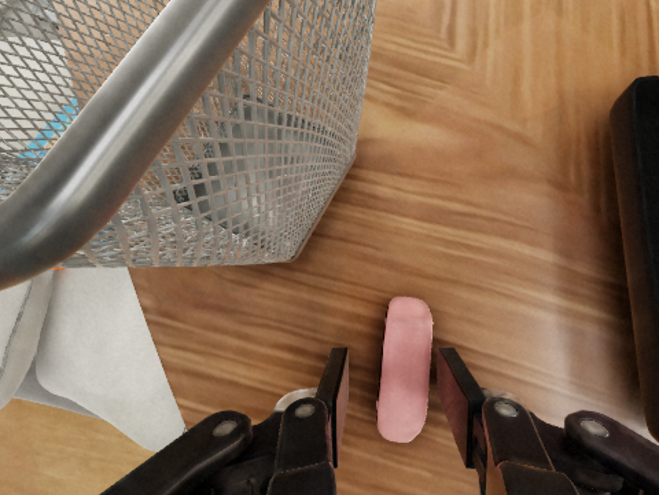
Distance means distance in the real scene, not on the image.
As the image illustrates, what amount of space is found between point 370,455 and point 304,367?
0.155ft

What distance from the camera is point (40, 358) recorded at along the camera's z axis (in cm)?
58.5

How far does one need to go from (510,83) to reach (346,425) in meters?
0.194

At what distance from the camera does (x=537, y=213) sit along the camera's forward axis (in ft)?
0.382

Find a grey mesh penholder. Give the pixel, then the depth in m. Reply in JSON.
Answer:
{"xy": [43, 220], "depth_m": 0.026}

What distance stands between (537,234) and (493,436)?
0.338ft

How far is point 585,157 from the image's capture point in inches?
4.59

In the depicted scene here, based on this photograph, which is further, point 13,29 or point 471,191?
point 471,191

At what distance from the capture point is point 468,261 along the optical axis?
4.69 inches

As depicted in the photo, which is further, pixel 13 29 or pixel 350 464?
pixel 350 464

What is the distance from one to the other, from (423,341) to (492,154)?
0.335 feet

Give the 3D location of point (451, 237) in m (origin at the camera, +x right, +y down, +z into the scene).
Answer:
(0.063, -0.005, 0.123)

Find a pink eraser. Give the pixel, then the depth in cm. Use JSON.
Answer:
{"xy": [411, 366], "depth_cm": 10.6}

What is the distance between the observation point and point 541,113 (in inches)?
4.93

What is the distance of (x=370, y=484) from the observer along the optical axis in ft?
0.364

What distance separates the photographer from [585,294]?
0.346 ft

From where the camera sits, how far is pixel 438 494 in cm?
10.5

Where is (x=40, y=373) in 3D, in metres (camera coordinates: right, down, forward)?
(-0.516, 0.236, 0.597)

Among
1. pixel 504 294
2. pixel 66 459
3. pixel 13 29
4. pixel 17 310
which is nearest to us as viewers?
pixel 13 29
